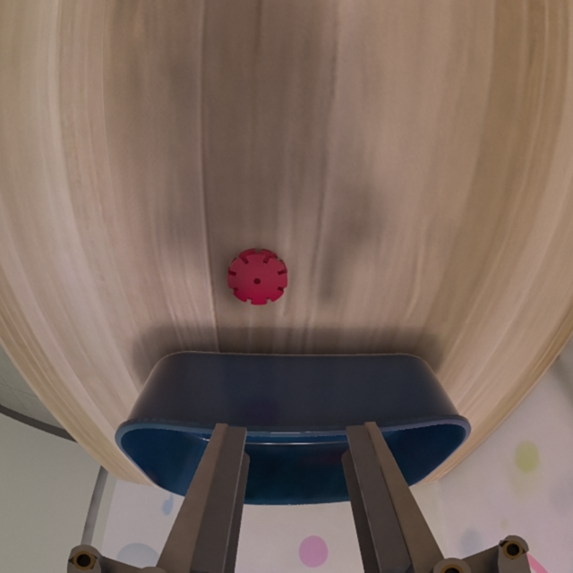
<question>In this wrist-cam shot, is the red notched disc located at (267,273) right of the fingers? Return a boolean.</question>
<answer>False</answer>
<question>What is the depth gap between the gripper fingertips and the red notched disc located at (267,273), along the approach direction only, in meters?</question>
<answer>0.061 m.</answer>
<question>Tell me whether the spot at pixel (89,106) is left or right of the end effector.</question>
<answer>Left.</answer>
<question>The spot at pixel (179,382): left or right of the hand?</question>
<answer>Left.</answer>
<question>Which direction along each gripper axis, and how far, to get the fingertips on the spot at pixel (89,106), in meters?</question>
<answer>Left 0.099 m, up 0.147 m, forward 0.029 m.</answer>
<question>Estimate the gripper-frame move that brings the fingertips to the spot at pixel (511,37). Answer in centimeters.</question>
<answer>Right 11.2 cm, up 19.3 cm, forward 1.8 cm.</answer>
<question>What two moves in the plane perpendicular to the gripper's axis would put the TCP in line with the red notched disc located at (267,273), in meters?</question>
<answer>Left 0.014 m, up 0.057 m.</answer>
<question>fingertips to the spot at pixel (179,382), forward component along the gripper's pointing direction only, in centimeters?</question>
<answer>5.2 cm.</answer>
